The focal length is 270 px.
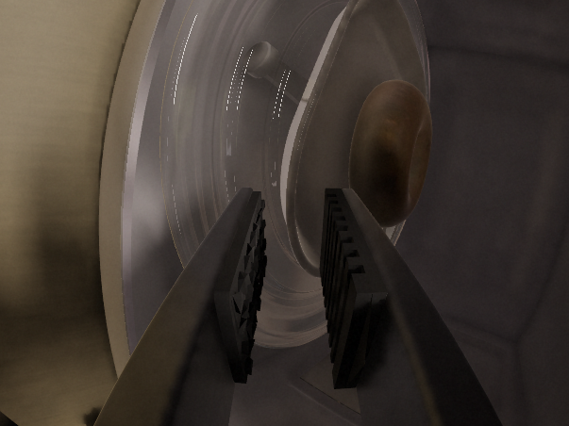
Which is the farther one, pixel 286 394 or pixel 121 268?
pixel 286 394

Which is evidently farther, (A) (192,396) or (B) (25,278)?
(B) (25,278)

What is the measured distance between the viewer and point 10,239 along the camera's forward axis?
0.07 meters

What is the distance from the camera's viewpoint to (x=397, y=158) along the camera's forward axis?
107 mm

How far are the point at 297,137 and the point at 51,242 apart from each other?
107 millimetres

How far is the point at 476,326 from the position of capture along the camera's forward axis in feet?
0.67

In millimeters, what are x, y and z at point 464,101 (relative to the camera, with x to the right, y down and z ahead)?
(179, -112, 214)

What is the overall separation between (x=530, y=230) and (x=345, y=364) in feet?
0.85

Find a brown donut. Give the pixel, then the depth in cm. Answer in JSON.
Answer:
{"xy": [395, 108], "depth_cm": 10.4}

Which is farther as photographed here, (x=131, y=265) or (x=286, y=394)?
(x=286, y=394)

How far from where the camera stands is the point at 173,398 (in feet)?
0.06

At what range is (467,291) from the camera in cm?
21.4

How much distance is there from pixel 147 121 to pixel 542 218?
290mm

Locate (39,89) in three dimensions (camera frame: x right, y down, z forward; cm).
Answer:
(-9.2, -4.6, 6.5)

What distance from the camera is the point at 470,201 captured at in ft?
0.72

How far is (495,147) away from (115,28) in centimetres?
29.6

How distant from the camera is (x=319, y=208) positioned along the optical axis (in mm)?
117

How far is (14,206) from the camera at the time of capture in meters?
0.07
